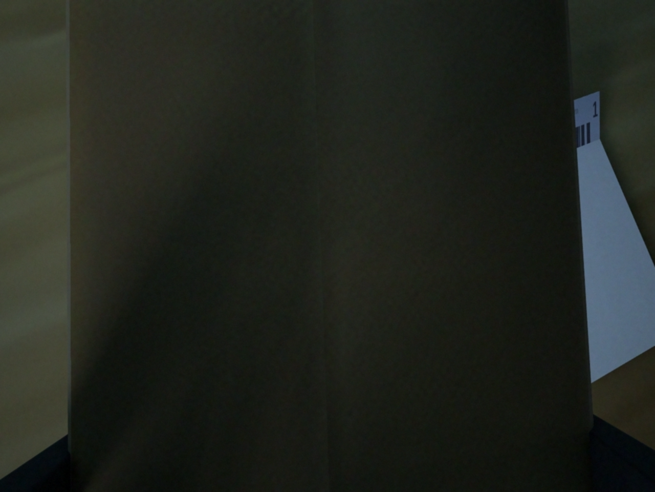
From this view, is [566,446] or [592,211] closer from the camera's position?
[566,446]

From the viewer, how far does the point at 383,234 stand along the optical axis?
80 millimetres

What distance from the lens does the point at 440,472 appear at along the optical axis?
7.9cm

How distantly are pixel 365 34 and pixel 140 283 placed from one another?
0.051 metres

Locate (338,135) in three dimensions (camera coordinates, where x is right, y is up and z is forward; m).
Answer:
(0.002, 0.016, 0.080)

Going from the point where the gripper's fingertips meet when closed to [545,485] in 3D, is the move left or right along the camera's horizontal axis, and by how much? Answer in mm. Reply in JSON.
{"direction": "right", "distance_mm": 33}

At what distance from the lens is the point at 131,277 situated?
0.084 metres

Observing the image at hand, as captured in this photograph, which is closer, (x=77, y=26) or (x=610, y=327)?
(x=77, y=26)

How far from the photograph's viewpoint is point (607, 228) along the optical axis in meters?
0.279

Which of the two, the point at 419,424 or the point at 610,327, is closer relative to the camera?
the point at 419,424

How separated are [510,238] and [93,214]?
0.217 ft

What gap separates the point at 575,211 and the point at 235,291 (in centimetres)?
5.7

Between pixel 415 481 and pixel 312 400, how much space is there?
0.76 inches

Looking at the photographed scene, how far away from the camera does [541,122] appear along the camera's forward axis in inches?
3.52

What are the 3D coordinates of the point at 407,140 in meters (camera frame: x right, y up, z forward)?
(0.012, 0.016, 0.083)

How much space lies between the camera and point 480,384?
82mm

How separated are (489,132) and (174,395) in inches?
2.49

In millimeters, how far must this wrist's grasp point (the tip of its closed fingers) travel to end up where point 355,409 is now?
35

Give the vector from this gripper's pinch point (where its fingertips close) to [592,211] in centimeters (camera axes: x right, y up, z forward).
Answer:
(13.4, 5.3, 17.0)

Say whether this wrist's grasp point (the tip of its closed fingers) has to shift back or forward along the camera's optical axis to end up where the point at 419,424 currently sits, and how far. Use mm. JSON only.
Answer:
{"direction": "back", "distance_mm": 29}

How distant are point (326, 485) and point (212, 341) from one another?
0.026m

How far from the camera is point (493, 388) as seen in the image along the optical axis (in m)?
0.083

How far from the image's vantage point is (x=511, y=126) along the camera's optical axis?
8.8 cm

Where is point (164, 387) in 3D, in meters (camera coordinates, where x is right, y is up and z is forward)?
(-0.024, -0.021, 0.082)

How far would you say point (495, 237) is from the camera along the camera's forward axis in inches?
3.36
